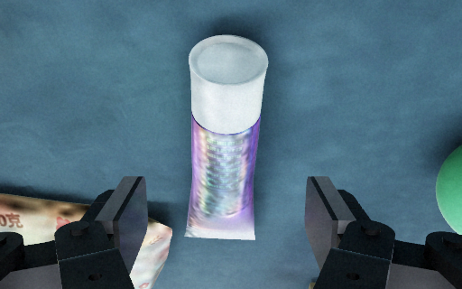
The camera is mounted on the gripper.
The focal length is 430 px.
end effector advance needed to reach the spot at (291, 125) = 0.091 meters
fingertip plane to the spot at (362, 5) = 0.055 meters
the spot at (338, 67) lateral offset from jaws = right 0.055 meters
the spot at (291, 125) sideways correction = right 0.036 meters
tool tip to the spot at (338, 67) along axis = 0.071 meters
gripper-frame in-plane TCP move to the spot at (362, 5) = right 0.059 meters, up 0.068 meters
